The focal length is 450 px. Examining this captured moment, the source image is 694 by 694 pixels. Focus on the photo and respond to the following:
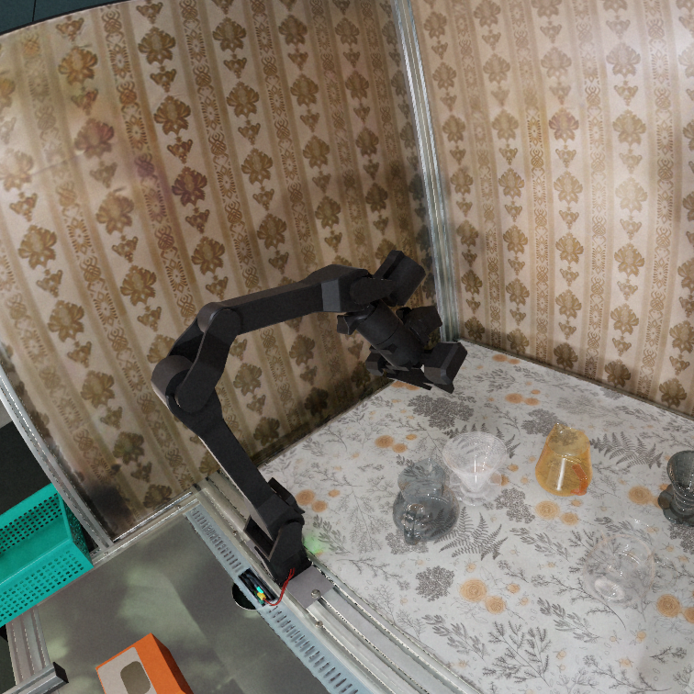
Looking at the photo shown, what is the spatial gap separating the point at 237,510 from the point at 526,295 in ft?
2.675

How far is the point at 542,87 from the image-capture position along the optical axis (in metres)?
0.764

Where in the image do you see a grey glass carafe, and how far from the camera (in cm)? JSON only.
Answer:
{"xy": [439, 513], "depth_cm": 63.7}

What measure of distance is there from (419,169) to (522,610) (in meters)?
0.982

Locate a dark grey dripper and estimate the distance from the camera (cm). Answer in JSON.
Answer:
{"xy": [690, 474], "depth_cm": 57.3}

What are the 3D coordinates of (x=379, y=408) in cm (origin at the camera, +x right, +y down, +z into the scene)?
(7.3, 13.8, 100.4)

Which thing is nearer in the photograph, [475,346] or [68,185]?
[68,185]

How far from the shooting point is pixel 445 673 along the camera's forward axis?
1.496 feet

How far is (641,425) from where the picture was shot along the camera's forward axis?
0.769 m

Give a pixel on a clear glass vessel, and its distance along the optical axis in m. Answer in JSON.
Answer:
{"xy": [618, 564], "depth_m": 0.451}

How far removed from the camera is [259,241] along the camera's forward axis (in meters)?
0.864

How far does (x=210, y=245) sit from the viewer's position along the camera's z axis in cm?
80.3

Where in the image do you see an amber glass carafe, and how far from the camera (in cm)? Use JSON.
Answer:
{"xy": [567, 450], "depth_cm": 72.7}

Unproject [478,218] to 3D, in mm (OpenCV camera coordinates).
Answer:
(318, -319, 1053)

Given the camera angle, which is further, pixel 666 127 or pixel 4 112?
pixel 666 127

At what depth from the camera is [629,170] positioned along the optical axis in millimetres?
708

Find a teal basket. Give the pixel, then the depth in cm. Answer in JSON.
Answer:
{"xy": [45, 560], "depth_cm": 64.1}

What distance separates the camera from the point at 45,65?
20.51 inches

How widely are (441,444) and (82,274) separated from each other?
0.727 m

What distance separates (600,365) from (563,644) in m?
0.675

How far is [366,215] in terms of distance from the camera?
1011 mm

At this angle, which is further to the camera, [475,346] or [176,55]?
[475,346]
